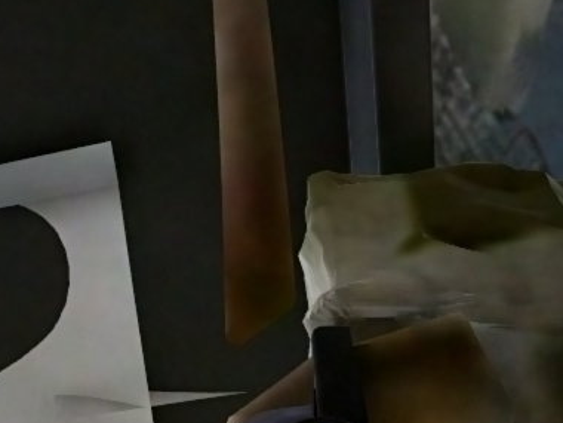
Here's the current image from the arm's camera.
Prompt: please estimate depth for the white paper located at x=62, y=410
Measure in centimetres.
Response: about 30.2 centimeters

Prompt: What's the distance from my viewpoint to pixel x=344, y=346? Measure in centimetres.
Response: about 15.4 centimeters

Prompt: What's the range from the camera to pixel x=283, y=34? Measure in centimetres.
Response: about 27.1 centimeters

Prompt: Give me the difference in range between pixel x=486, y=82 and pixel x=405, y=178, the first being farther. Measure in centimetres.
Response: about 17.3 centimeters

Prompt: Of pixel x=548, y=101 and pixel x=347, y=337, which lies nearer to the camera?
Response: pixel x=347, y=337

Prompt: how far away is pixel x=517, y=70 from the camera in this shot
Measure in centimetres.
Response: about 39.0 centimeters

